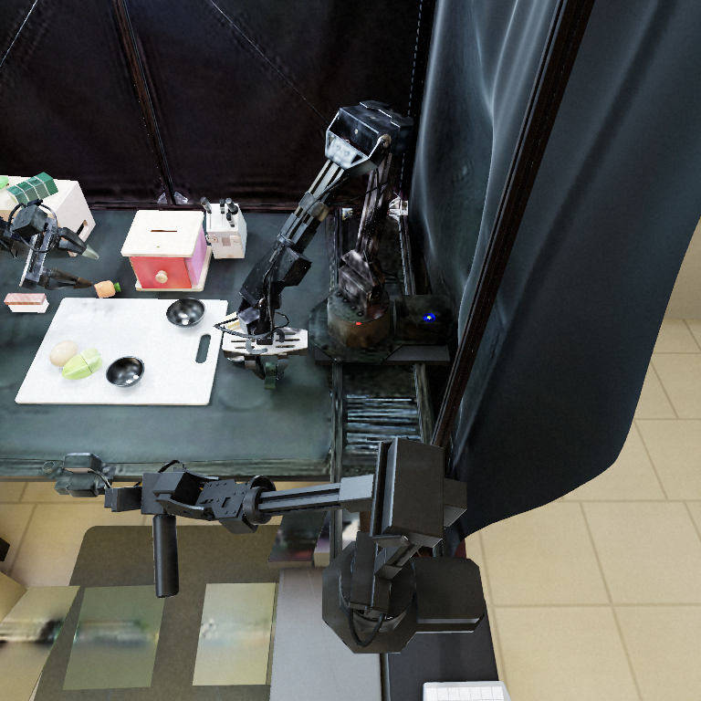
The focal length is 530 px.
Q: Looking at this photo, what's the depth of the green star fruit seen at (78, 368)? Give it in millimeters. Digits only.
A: 997
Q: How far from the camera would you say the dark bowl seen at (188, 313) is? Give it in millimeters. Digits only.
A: 1134
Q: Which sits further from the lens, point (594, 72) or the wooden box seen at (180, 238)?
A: wooden box seen at (180, 238)
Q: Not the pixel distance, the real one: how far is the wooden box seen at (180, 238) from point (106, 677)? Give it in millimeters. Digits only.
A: 1135
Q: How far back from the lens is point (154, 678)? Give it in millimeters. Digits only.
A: 1358
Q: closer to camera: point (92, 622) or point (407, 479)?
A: point (407, 479)
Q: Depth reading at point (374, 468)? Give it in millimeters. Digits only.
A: 925
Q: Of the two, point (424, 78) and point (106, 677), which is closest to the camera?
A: point (424, 78)
